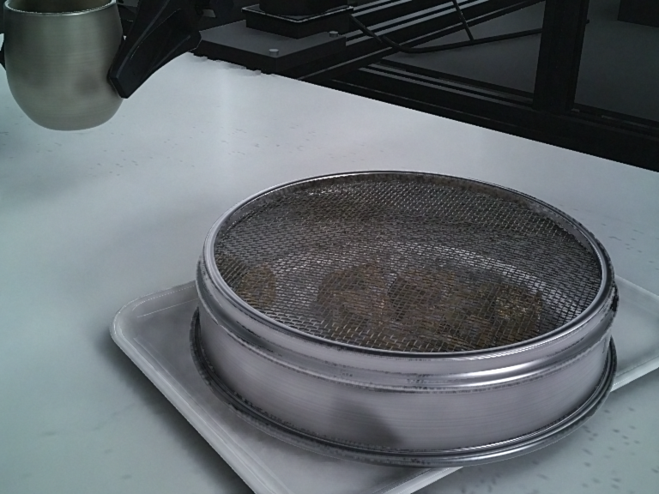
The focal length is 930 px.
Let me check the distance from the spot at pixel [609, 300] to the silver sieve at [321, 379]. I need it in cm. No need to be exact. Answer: 13 centimeters
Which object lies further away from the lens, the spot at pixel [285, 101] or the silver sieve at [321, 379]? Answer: the spot at pixel [285, 101]
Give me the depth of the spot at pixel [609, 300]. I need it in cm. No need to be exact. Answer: 41 centimeters
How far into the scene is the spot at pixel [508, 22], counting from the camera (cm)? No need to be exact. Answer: 120 centimeters
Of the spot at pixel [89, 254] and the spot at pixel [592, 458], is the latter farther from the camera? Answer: no
